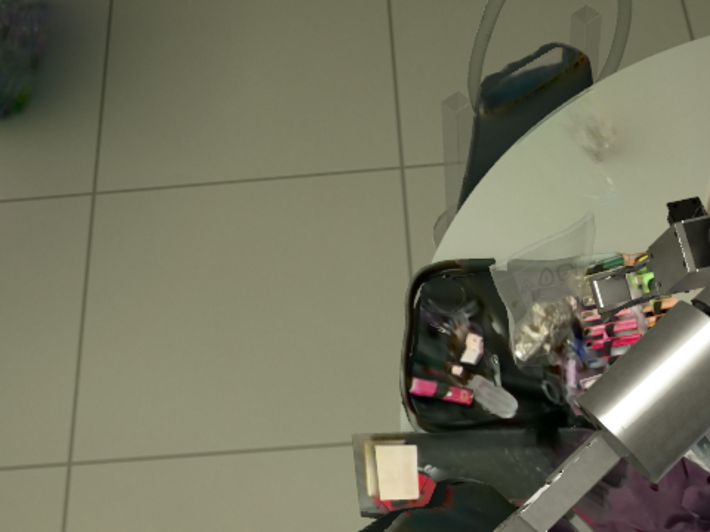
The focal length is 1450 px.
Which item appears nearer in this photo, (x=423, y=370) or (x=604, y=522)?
(x=604, y=522)

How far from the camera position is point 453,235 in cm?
175.0

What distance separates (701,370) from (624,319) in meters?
0.733

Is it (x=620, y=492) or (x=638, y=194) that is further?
(x=638, y=194)

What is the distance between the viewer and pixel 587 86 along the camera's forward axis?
1967 millimetres

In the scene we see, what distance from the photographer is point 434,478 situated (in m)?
1.534

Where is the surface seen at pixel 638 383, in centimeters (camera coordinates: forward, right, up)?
(90.1, 17.5, -7.3)

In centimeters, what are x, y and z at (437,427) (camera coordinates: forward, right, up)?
(155.9, 8.8, -17.4)

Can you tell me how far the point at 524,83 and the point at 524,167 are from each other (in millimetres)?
155

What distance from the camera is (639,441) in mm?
893

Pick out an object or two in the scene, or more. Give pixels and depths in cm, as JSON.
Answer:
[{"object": "beige paper card", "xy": [404, 486], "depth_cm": 152.0}]

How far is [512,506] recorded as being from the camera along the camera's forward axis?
148.1 centimetres

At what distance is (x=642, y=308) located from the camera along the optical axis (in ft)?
5.259

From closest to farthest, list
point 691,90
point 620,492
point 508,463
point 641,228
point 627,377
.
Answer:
point 627,377, point 620,492, point 508,463, point 641,228, point 691,90

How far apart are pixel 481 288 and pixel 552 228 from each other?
0.432 feet

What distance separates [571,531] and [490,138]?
66.5 centimetres

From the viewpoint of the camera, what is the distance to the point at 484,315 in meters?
1.658

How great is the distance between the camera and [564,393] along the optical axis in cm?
158.1
